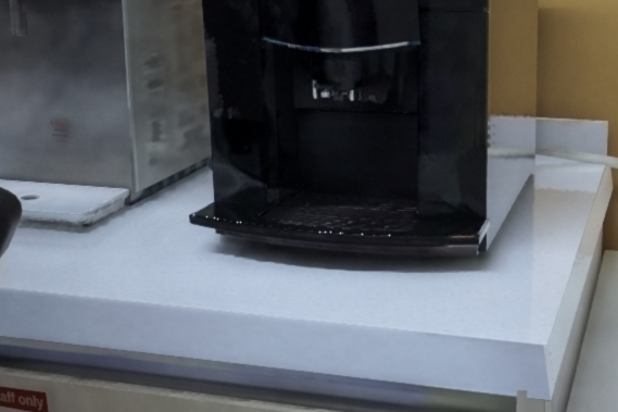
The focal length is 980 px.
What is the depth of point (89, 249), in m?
0.967
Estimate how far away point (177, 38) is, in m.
1.178
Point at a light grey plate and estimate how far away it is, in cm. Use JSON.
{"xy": [87, 195], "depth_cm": 107.3}
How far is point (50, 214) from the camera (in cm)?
101.1
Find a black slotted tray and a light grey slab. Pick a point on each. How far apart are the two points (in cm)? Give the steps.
Black slotted tray: pixel (297, 198), depth ≈ 99.9 cm
Light grey slab: pixel (97, 215), depth ≈ 104.5 cm
Offset across the image ≈ 22.1 cm
Depth offset = 104.5 - 99.9 = 4.6 cm
Distance = √(offset across the image² + depth offset²) = √(22.1² + 4.6²) = 22.6 cm
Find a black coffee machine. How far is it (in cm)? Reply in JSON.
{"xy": [341, 86], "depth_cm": 90.2}
